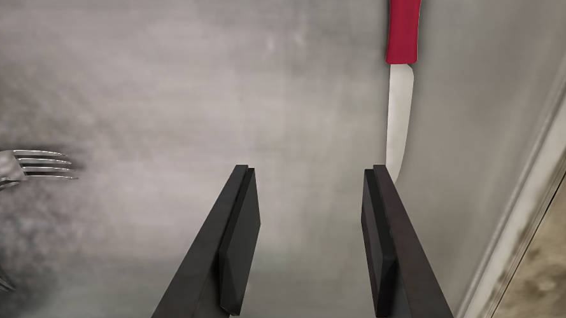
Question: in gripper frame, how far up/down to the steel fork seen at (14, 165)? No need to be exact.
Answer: Down: 2 in.

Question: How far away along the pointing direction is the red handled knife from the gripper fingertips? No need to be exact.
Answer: 4 in.

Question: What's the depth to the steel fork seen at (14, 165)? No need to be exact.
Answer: 9 in.

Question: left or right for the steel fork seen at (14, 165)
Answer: Left.

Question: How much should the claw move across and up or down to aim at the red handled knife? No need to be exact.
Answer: Right: 2 in, then up: 1 in.

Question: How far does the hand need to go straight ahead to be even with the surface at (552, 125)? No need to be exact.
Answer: 4 in.

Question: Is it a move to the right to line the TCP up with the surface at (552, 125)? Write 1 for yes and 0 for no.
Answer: 1

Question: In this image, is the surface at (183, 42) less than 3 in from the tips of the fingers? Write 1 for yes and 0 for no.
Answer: 0

